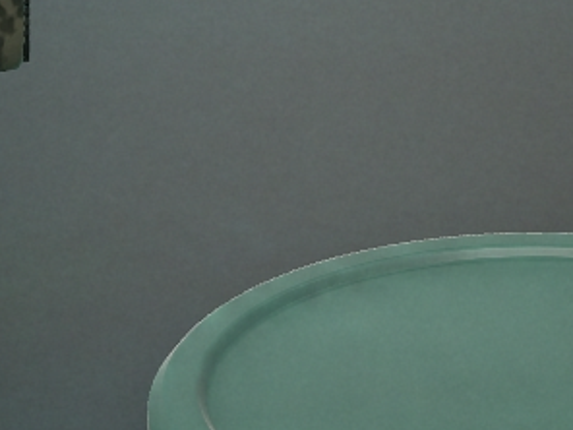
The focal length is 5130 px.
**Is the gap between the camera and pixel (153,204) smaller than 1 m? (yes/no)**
Yes.

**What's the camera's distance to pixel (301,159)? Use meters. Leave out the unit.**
0.596

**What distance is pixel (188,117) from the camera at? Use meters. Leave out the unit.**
0.609

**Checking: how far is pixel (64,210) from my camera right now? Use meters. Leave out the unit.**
0.583

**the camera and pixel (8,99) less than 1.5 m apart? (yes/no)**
Yes.

